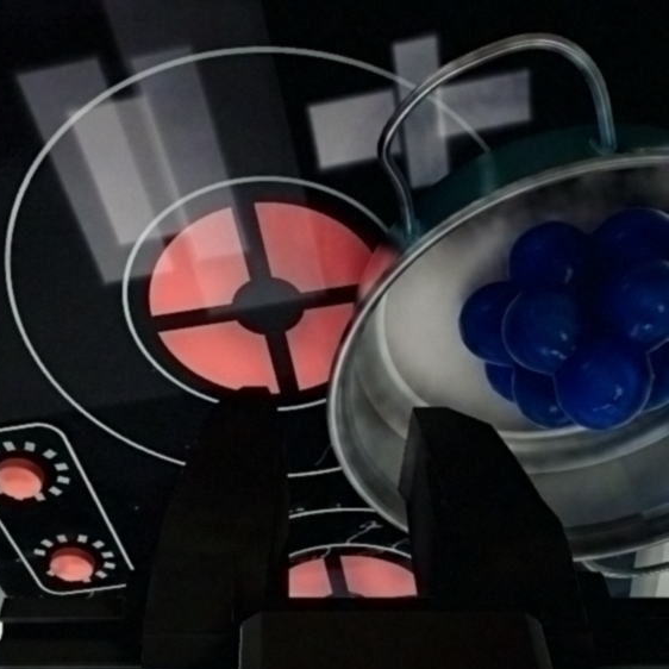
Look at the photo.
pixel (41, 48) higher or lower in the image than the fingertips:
Higher.
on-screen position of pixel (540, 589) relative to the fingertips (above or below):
Below.
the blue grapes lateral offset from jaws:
41 millimetres to the right.
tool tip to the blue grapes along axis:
8 millimetres.
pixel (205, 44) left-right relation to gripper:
Left.
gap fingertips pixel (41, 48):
85 millimetres.
